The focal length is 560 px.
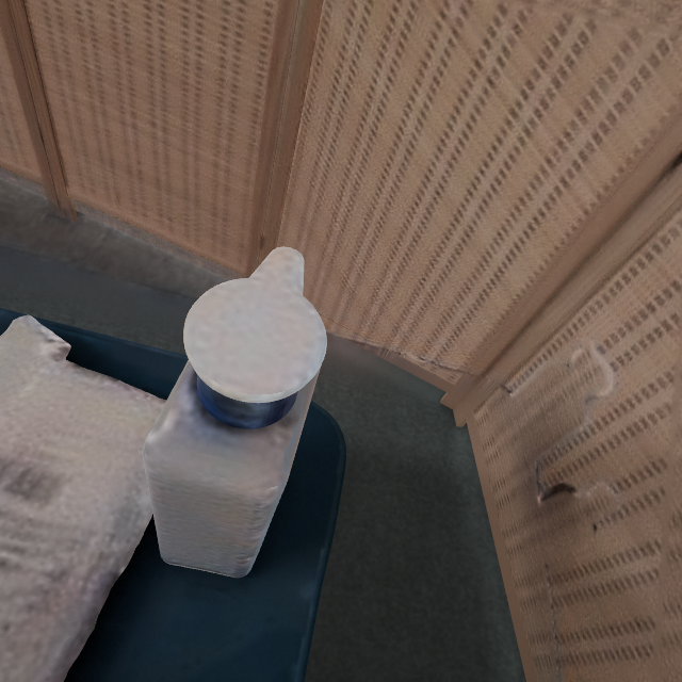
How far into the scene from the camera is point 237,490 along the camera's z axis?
0.568 ft

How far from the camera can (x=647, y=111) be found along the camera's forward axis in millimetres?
656

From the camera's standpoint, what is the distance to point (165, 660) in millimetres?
254

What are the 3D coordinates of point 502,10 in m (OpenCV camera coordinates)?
(0.186, -0.380, 0.645)

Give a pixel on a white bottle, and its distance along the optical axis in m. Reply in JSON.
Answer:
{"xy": [198, 508], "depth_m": 0.194}

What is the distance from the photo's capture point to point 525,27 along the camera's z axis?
647 millimetres

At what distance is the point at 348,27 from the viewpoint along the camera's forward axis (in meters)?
0.737

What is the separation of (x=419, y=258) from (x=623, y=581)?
566 millimetres

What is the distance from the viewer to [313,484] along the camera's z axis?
314 mm

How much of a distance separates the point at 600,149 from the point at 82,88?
858 mm

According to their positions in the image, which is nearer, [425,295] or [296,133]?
[296,133]

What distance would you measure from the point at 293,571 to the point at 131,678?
8.5 cm

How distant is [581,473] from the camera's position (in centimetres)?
82.0

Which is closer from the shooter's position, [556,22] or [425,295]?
[556,22]

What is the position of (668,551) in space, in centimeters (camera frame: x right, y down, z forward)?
(38.7, 24.9, 66.2)

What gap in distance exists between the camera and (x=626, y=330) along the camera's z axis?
747 mm

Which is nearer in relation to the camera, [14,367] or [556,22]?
[14,367]

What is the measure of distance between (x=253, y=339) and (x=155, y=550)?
0.580 ft
